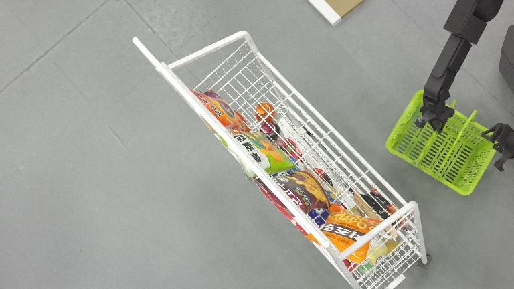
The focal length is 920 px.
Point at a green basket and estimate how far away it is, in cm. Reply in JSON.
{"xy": [407, 123], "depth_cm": 347.2}
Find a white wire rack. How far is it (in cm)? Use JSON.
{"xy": [322, 239], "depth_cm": 201.0}
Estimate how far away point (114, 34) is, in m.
3.898
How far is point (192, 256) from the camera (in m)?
3.560
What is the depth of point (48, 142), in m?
3.816
